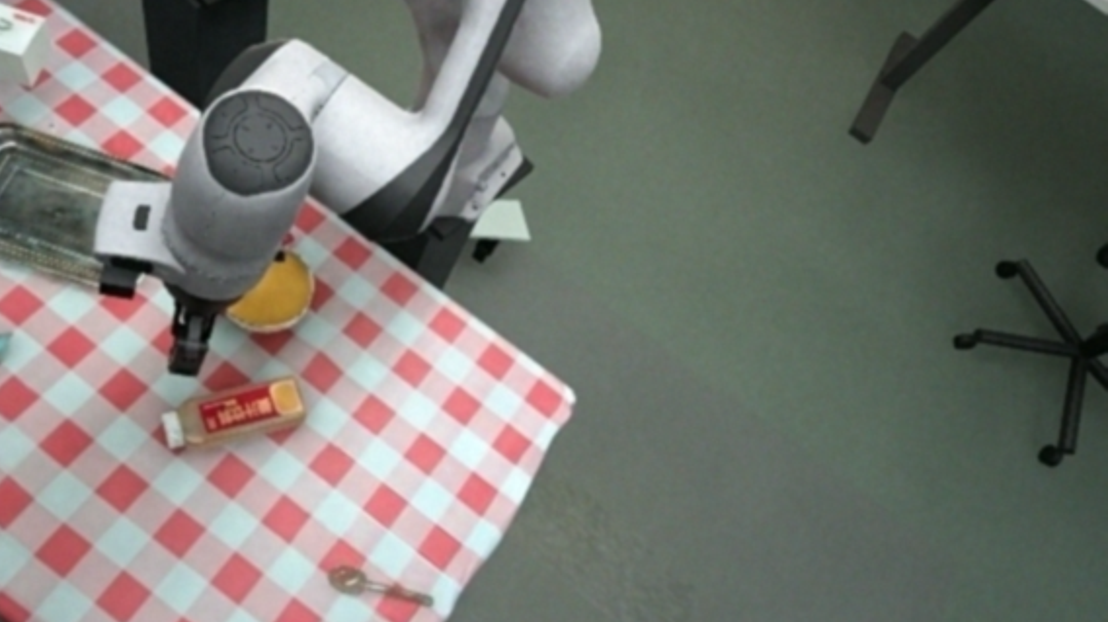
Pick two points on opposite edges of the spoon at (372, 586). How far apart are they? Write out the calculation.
Real span ≈ 12.2 cm
Endpoints: (328, 575), (433, 601)
Apparent span = √((433 - 328)² + (601 - 575)²) = 108 px
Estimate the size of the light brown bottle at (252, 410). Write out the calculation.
Real span ≈ 13.5 cm
Endpoints: (181, 427), (302, 399)
Apparent span = √((302 - 181)² + (427 - 399)²) = 124 px
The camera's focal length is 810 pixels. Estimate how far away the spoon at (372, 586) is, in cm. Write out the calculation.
Distance = focal length · real span / apparent span = 810 · 12.2 / 108 = 91.5 cm
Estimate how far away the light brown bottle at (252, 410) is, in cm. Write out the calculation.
Distance = focal length · real span / apparent span = 810 · 13.5 / 124 = 88.2 cm
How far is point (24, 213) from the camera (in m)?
0.999
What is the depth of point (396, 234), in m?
0.622
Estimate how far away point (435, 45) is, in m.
0.916
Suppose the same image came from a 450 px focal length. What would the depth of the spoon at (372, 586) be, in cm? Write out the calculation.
Distance = focal length · real span / apparent span = 450 · 12.2 / 108 = 50.8 cm
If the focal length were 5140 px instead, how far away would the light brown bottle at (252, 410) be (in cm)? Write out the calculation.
Distance = focal length · real span / apparent span = 5140 · 13.5 / 124 = 559.6 cm
